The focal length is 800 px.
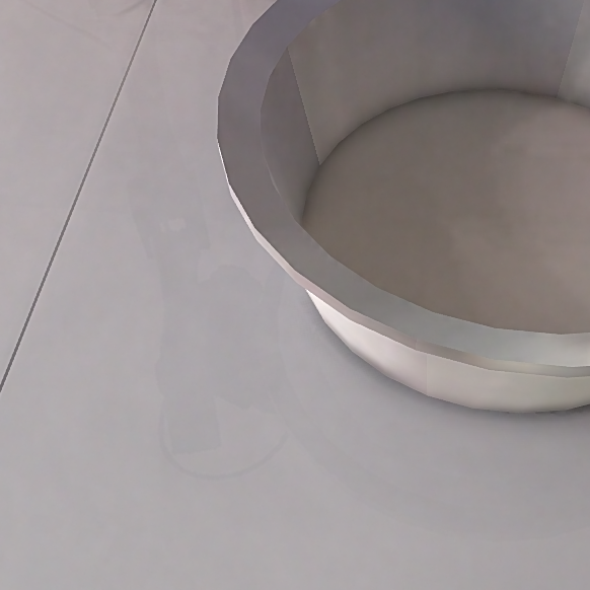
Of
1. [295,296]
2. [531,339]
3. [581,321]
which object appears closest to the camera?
[531,339]

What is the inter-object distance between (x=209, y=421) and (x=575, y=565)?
0.761 ft

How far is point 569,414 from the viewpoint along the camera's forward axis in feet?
1.60

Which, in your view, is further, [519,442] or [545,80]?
[545,80]

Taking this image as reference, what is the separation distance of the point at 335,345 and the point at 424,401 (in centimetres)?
7.1

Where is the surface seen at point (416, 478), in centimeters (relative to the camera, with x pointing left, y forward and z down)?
(-7.2, 46.9, 11.0)

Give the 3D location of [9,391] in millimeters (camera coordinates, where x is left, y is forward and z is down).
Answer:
(185, 524, 63)

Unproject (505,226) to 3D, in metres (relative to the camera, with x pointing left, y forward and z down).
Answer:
(-0.151, 0.567, -0.049)

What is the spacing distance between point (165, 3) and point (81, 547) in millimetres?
521

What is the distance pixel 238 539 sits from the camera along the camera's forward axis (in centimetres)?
45.5

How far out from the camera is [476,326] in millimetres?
395

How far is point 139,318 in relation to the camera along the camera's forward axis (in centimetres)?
55.2

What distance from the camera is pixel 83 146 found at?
65.7cm

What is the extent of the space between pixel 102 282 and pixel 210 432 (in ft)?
0.48

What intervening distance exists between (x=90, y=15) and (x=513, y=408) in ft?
1.77

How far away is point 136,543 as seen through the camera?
45.8cm

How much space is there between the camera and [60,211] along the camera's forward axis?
2.022 feet

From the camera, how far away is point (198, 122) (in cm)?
66.7

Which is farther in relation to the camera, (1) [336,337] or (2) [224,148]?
(1) [336,337]

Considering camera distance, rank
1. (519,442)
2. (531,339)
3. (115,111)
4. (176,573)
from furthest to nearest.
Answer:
(115,111) → (519,442) → (176,573) → (531,339)

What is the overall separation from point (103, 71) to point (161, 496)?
40.5 cm

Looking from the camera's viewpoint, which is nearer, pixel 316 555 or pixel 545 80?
pixel 316 555

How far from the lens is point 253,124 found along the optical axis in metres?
0.49
